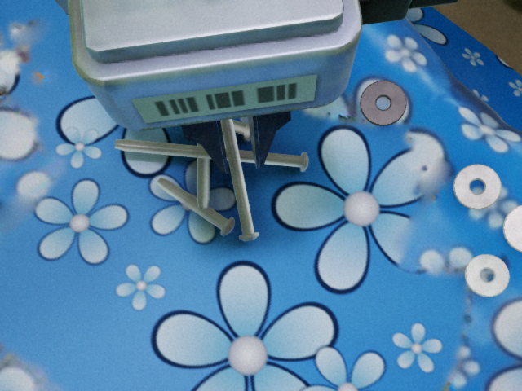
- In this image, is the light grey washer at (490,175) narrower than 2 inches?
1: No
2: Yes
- 2
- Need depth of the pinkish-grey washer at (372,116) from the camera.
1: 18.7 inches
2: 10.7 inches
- 2
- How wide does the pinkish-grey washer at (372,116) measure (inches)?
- 0.7 inches.
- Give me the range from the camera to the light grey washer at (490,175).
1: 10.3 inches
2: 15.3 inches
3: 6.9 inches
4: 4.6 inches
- 1
